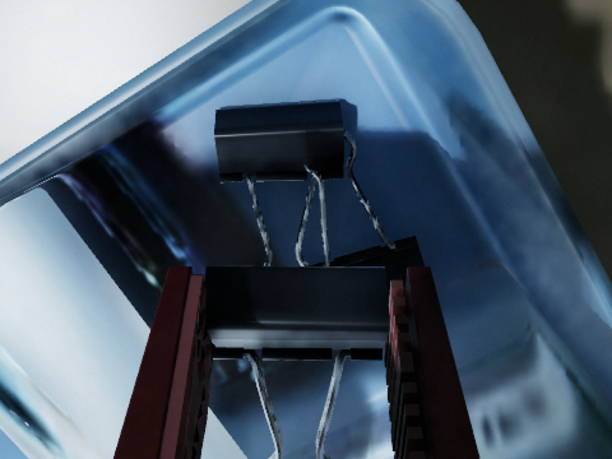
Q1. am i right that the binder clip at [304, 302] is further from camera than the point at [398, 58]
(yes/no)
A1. No

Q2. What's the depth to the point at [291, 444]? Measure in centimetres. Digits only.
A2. 24.6

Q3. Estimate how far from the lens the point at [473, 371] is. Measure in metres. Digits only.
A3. 0.232

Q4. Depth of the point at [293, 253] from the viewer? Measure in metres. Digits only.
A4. 0.227

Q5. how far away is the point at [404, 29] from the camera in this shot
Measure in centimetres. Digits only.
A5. 15.7

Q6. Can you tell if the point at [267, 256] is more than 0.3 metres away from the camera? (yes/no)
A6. No

